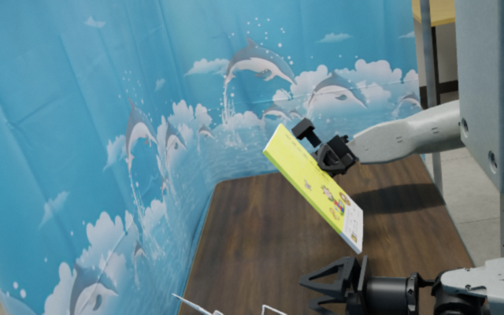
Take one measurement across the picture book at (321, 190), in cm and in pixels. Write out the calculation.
Actual size ≈ 24.4 cm
Edges: (271, 137), (363, 235)
Size in pixels = √((363 - 271)² + (235 - 137)²) = 134 px
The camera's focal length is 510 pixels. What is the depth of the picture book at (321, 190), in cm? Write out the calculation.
Distance = focal length · actual size / size in pixels = 510 · 24.4 / 134 = 92.9 cm
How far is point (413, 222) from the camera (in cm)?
114.5
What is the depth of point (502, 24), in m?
0.581
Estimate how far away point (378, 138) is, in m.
1.124
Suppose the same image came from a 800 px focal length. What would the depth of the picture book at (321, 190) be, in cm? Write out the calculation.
Distance = focal length · actual size / size in pixels = 800 · 24.4 / 134 = 145.7 cm
